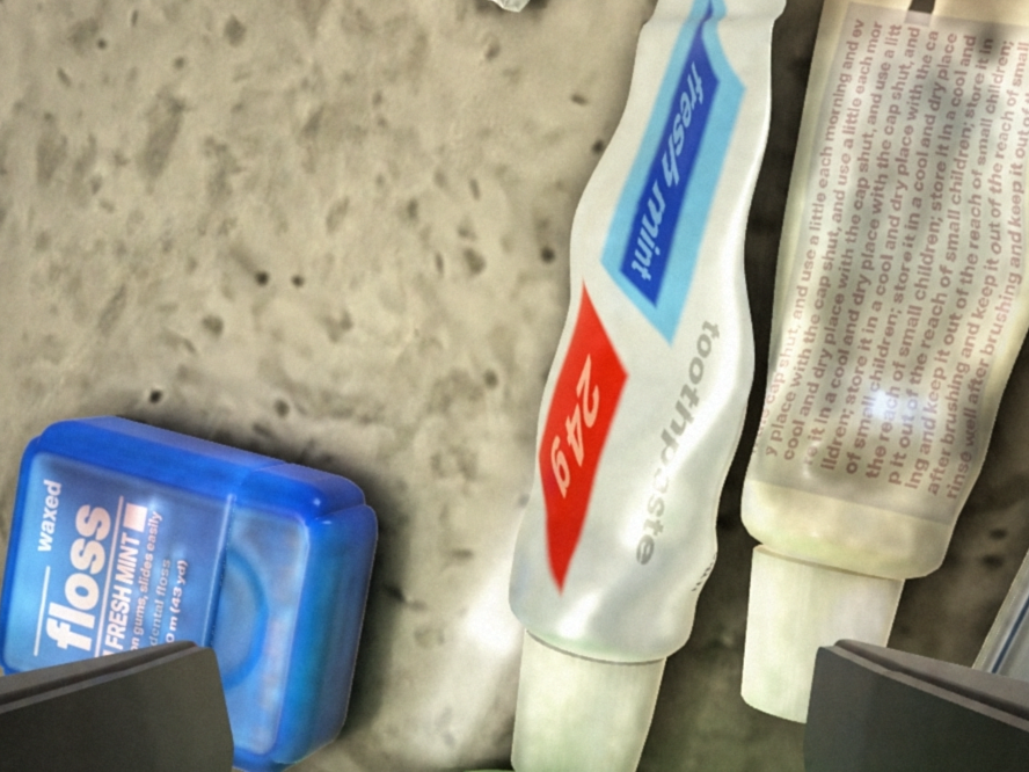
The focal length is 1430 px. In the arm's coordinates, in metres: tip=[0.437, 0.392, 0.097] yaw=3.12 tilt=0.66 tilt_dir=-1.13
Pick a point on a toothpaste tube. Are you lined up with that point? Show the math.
Toothpaste tube: at (657, 240)
Spot straight below the gripper: (755, 523)
Offset right in the picture ≈ -0.007 m
Offset up in the picture ≈ 0.036 m
Picture right, in the arm's axes = (cos(yaw), sin(yaw)) = (cos(3.12), sin(3.12)) = (-1.000, 0.022)
Picture up, in the arm's axes = (-sin(yaw), cos(yaw)) = (-0.022, -1.000)
Move = offset right × picture right + offset up × picture up = -0.007 × (-1.000, 0.022) + 0.036 × (-0.022, -1.000) = (0.006, -0.036) m
Goal = tip + move = (0.437, 0.392) + (0.006, -0.036) = (0.443, 0.356) m
Length of the move = √(0.006² + (-0.036)²) = 0.036 m
Lined up (within 0.02 m)? 0.036 ≥ 0.02, so no
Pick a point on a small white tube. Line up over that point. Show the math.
Small white tube: at (874, 356)
Spot straight below the gripper: (755, 523)
Offset right in the picture ≈ 0.018 m
Offset up in the picture ≈ 0.022 m
Picture right, in the arm's axes = (cos(yaw), sin(yaw)) = (cos(3.12), sin(3.12)) = (-1.000, 0.022)
Picture up, in the arm's axes = (-sin(yaw), cos(yaw)) = (-0.022, -1.000)
Move = offset right × picture right + offset up × picture up = 0.018 × (-1.000, 0.022) + 0.022 × (-0.022, -1.000) = (-0.018, -0.022) m
Goal = tip + move = (0.437, 0.392) + (-0.018, -0.022) = (0.419, 0.370) m
Length of the move = √((-0.018)² + (-0.022)²) = 0.028 m
Lined up before the move (within 0.02 m)? 0.028 ≥ 0.02, so no
